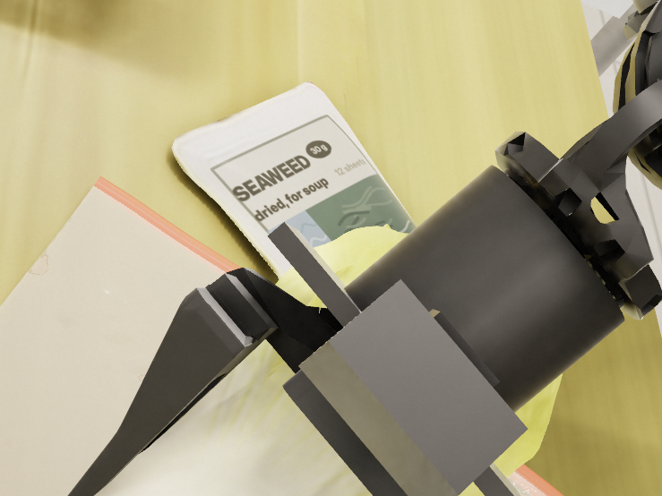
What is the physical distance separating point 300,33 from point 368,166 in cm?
8.9

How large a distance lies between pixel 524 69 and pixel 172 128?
240 millimetres

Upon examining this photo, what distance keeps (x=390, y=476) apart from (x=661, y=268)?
1769 millimetres

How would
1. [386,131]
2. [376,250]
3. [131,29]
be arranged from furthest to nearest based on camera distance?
[386,131]
[131,29]
[376,250]

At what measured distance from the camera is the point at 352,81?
2.240 ft

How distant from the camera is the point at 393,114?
683 millimetres

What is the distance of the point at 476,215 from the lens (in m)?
0.390

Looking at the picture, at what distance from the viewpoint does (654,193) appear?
219.9 centimetres

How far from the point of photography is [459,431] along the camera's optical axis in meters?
0.309

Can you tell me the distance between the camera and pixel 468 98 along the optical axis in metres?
0.723

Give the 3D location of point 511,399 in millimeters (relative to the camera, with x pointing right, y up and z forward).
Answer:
(48, -41, 392)

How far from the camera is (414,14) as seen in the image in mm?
744

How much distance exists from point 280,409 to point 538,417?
97 millimetres

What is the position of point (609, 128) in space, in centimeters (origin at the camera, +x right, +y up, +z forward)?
(7.0, 3.0, 36.8)

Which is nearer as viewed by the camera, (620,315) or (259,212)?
(620,315)

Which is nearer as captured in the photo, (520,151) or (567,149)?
(520,151)

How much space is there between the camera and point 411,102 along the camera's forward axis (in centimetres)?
69.6

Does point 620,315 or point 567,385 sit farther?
point 567,385

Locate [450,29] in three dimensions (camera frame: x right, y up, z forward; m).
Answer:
(0.061, 0.112, 0.753)

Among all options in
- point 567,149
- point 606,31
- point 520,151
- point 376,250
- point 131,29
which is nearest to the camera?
point 520,151

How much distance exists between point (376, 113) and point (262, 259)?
5.02 inches

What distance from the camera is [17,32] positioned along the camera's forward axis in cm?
58.7

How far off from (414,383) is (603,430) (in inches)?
13.07
